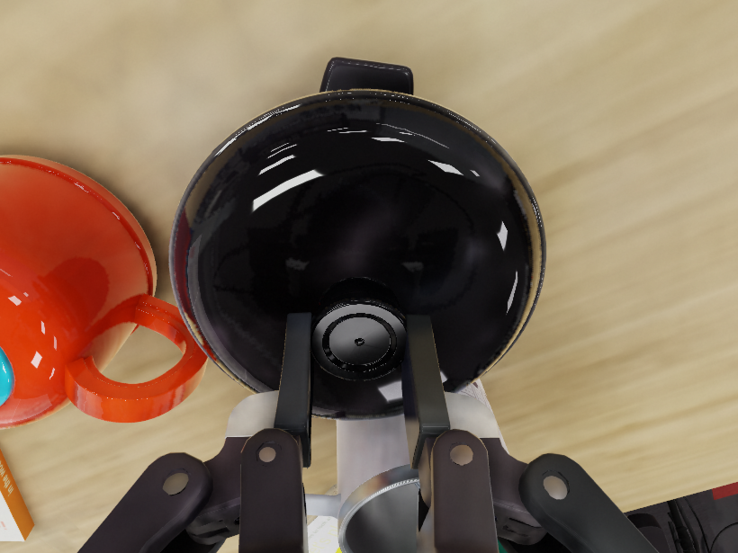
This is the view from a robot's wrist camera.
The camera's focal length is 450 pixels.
Is the camera more than 0.3 meters away from pixel x=619, y=505? (yes/no) -> yes
Is the camera more than 0.09 meters away from pixel x=148, y=57? (yes/no) -> yes
Is the camera more than 0.35 meters away from the red teapot located at x=60, y=305? (yes/no) -> no
Is the camera more than 0.05 meters away from pixel x=436, y=522? (yes/no) -> yes
